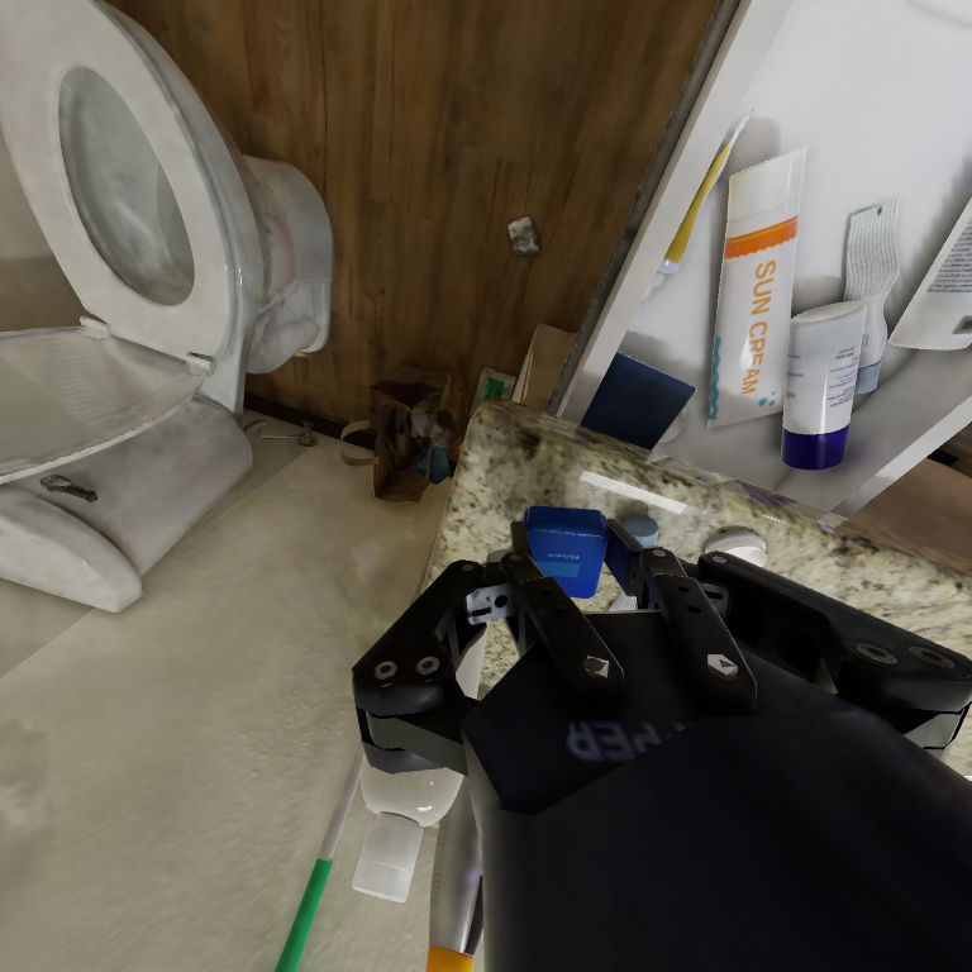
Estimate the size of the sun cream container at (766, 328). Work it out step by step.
Real span ~ 14.1 cm
Edge pixels: (744, 420), (762, 211)
Span in the image = sqrt((762 - 744)**2 + (420 - 211)**2) = 210 px
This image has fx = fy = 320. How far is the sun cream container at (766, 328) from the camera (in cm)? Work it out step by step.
Distance = focal length * real span / span in the image = 320 * 14.1 / 210 = 21.5 cm
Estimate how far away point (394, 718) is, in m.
0.072
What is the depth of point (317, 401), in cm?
113.4
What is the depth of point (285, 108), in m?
0.731
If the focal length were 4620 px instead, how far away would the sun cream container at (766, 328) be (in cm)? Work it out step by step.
Distance = focal length * real span / span in the image = 4620 * 14.1 / 210 = 310.2 cm
